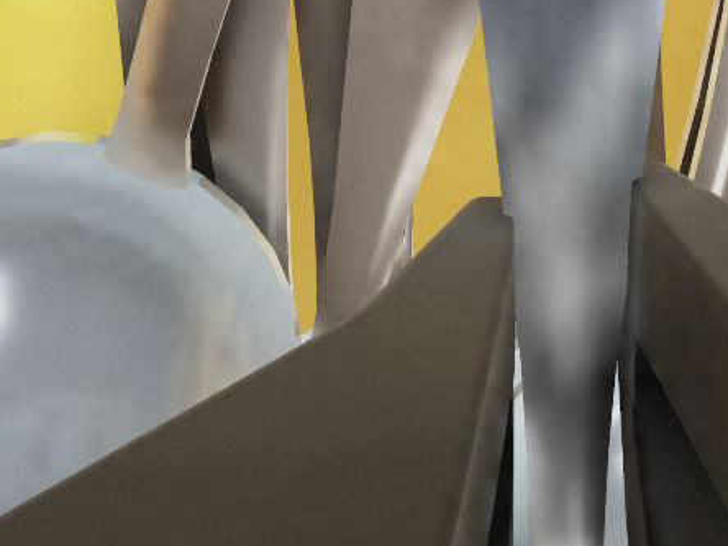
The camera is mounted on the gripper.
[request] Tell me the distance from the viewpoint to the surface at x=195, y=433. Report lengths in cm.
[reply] 6.3 cm.
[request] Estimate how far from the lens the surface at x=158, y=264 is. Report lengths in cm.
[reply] 16.7 cm.
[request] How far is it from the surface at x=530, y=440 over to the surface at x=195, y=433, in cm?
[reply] 5.8 cm.
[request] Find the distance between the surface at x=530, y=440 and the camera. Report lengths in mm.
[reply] 118 mm.
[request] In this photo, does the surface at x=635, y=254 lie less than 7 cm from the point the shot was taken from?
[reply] No.
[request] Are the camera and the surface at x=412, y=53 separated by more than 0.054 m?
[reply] Yes.
